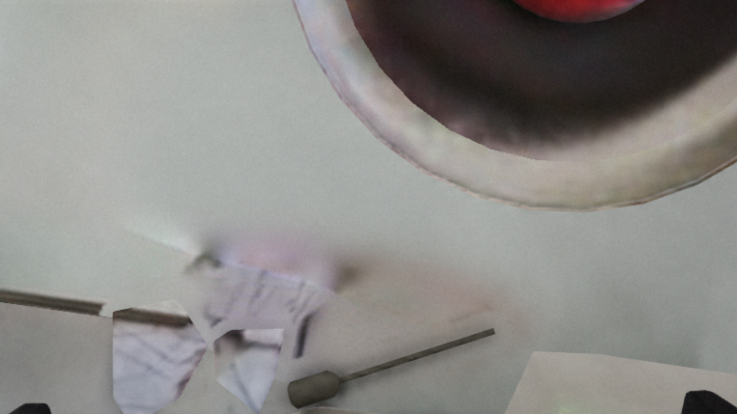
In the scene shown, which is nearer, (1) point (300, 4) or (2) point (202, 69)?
(1) point (300, 4)

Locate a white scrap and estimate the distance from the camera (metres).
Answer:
[173,347], 0.451 metres

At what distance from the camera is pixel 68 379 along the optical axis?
1.496ft

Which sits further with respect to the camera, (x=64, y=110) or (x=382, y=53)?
(x=64, y=110)

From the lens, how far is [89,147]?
0.44 metres

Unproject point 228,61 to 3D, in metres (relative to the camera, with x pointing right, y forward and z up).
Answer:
(-0.070, 0.432, 0.073)

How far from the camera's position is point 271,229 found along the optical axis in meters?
0.44

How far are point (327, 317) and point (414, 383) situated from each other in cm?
5.7

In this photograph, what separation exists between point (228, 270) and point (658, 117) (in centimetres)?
29.0

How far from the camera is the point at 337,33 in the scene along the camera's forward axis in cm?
19.6

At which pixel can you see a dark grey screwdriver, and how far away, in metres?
(330, 387), 0.436 metres

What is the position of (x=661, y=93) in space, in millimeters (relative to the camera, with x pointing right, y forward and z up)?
(66, 195, 26)

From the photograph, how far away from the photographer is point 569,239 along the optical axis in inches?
17.17

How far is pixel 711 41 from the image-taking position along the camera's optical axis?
19.3 centimetres

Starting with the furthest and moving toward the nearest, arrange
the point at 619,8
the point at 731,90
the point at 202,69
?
the point at 202,69 > the point at 731,90 > the point at 619,8

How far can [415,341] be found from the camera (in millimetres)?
446

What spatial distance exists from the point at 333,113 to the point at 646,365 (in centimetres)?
19.0

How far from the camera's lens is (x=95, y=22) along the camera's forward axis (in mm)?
432

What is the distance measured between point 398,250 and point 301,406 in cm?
9.4
